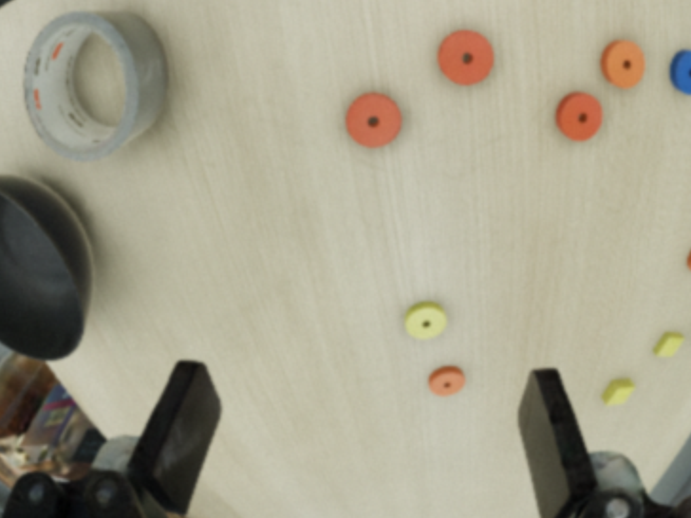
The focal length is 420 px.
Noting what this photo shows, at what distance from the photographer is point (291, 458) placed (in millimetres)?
487

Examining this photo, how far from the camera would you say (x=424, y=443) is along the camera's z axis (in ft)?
1.546

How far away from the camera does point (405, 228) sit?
0.318 meters

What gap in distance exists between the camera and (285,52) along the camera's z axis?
9.82 inches

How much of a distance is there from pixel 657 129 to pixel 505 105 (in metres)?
0.142

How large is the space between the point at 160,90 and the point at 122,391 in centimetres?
34.4

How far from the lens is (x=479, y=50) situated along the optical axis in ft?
0.776

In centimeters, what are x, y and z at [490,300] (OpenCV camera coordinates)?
(12.6, 3.8, 35.5)

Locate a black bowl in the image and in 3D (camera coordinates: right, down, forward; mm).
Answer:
[23,240], at (-304, -13, 321)

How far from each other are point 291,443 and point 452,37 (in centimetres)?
44.5

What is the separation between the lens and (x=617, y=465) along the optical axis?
0.070 meters

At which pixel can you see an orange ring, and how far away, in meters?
(627,57), 0.230 meters

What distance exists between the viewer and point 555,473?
75 mm

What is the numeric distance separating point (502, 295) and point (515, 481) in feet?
1.249

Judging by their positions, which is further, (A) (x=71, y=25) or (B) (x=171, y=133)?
(B) (x=171, y=133)

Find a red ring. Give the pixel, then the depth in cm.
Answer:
(579, 103), 25.1 cm

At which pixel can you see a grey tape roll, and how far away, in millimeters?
[40, 84], 215 millimeters

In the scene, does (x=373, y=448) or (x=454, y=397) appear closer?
(x=454, y=397)

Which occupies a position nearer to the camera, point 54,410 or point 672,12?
point 672,12

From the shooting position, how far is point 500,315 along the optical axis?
36.5 centimetres

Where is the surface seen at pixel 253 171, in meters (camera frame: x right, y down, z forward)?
(-0.066, -0.061, 0.294)
